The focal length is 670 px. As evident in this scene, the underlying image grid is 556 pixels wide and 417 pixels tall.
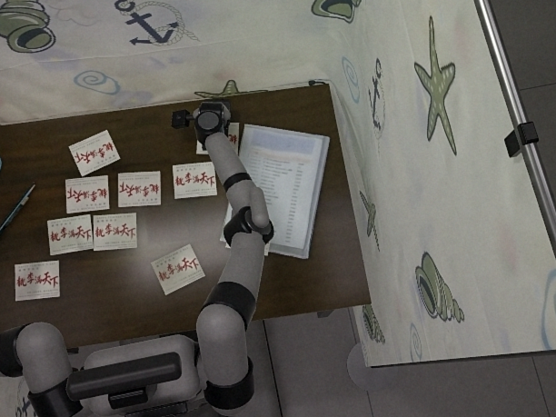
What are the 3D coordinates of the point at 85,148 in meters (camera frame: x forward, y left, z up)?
(1.736, 0.501, 0.157)

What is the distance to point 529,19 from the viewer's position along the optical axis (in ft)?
8.782

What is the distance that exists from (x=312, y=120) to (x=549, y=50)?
54.30 inches

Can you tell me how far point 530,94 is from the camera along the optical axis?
2597mm

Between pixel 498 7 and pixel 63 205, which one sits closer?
pixel 63 205

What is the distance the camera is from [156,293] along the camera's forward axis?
1649 millimetres

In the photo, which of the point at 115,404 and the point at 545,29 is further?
the point at 545,29

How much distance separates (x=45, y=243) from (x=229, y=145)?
1.872 ft

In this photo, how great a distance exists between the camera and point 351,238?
1690 mm

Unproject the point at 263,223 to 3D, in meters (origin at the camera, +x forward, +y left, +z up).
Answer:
(1.325, 0.030, -0.031)

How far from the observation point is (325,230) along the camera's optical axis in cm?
169.5

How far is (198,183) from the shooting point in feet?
5.634

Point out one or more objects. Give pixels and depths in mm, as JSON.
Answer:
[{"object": "white greeting card", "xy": [114, 229], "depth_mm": 1685}]

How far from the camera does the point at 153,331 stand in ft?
5.337

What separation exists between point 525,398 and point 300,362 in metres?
0.794

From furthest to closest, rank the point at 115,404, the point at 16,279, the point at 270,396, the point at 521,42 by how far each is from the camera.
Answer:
the point at 521,42 > the point at 270,396 > the point at 16,279 > the point at 115,404

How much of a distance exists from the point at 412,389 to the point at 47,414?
147.2 centimetres

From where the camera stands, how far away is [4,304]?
1637mm
